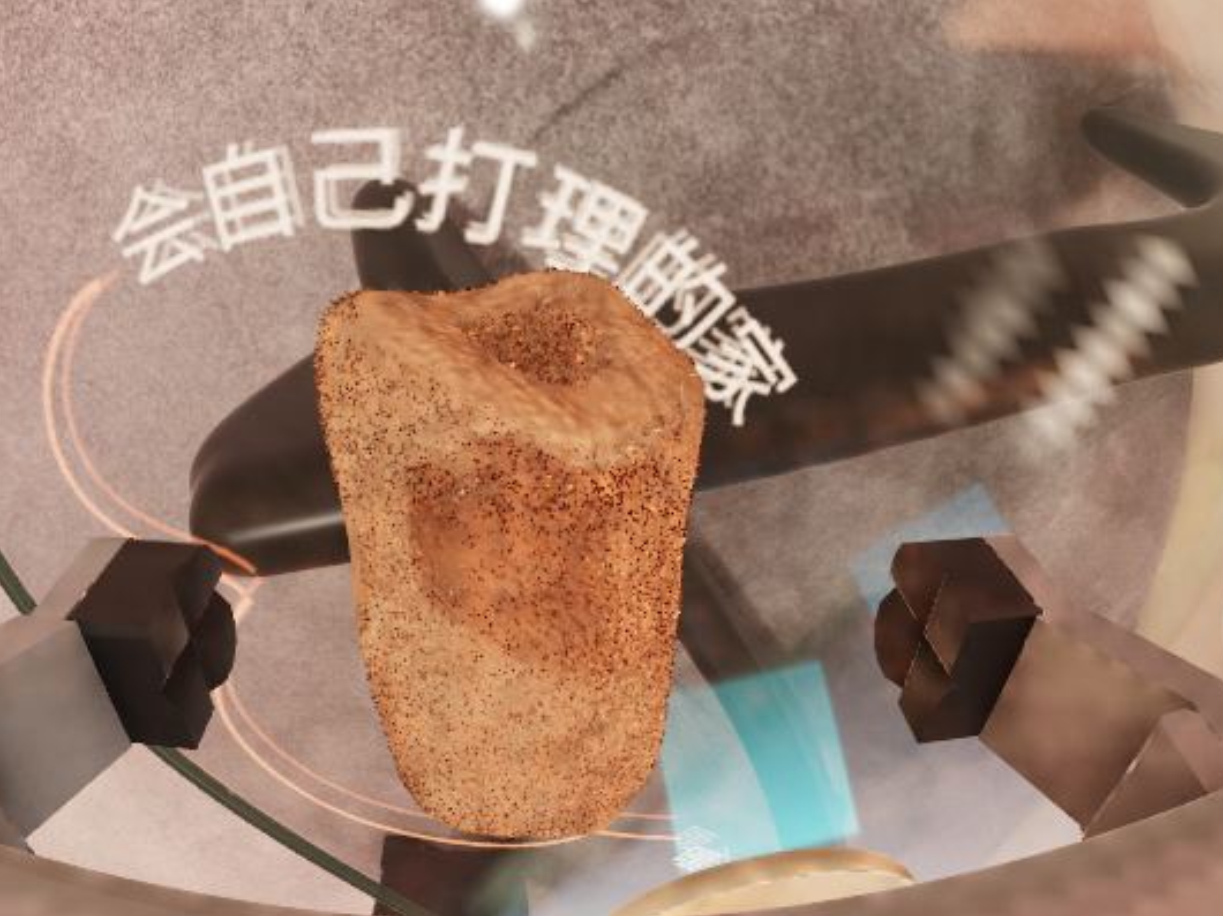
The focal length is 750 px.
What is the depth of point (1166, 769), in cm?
4.3
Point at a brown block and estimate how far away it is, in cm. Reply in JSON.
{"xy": [515, 395], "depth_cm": 15.1}
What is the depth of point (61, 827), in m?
0.968
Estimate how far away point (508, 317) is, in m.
0.168
